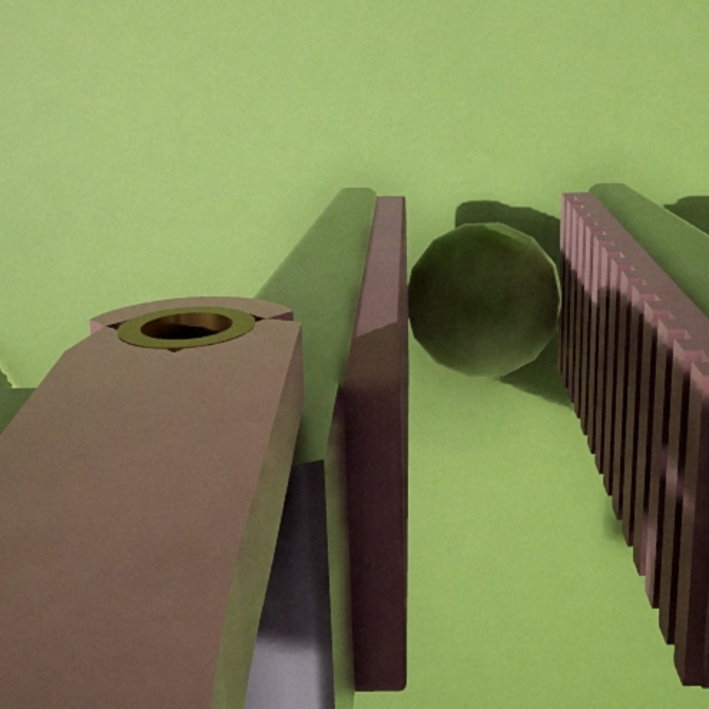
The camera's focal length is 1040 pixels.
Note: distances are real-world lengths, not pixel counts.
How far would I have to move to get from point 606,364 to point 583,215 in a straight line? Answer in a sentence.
The distance of point 606,364 from point 583,215 is about 0.7in.
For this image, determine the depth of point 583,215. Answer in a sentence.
The scene depth at point 583,215 is 3.8in.
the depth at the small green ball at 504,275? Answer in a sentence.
The camera sees the small green ball at 504,275 at a depth of 4.1in.
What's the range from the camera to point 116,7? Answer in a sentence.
The camera sees point 116,7 at a depth of 5.0in.
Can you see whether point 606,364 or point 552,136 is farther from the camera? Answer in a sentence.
Of the pair point 606,364 and point 552,136, the one farther out is point 552,136.
